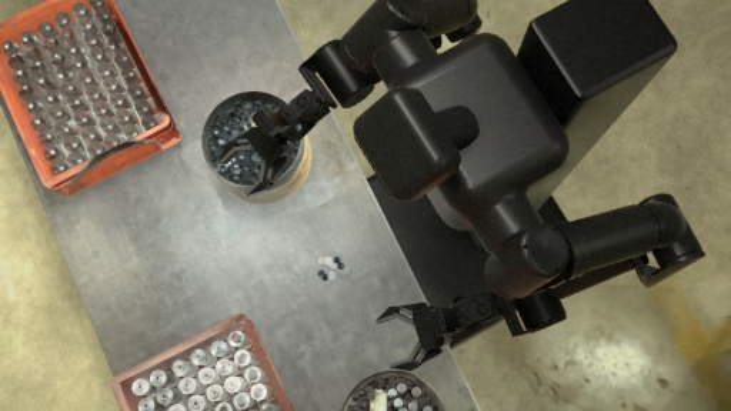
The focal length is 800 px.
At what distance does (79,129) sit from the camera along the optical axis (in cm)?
183.2

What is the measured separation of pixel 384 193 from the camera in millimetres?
2422

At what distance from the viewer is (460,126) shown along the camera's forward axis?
1.204m

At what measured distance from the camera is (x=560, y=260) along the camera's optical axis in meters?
1.199

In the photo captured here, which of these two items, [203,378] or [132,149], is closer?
[203,378]

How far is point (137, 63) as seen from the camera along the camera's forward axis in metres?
1.790

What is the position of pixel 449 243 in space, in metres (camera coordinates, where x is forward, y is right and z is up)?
(2.384, 0.249, -0.113)

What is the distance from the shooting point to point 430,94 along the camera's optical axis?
49.19 inches

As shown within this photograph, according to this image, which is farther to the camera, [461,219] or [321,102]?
[321,102]

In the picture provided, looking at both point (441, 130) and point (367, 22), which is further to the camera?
point (367, 22)

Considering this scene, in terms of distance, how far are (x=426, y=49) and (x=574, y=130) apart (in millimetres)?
287

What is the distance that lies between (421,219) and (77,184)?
3.305 feet

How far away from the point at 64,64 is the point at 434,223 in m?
1.122

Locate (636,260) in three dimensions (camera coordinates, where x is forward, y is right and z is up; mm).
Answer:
(1400, 473, -96)

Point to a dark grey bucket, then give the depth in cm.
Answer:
(416, 378), 160.4 cm

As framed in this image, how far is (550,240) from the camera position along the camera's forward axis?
1211 mm

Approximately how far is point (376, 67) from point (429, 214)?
111.7 cm

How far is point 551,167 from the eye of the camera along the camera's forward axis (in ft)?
4.070
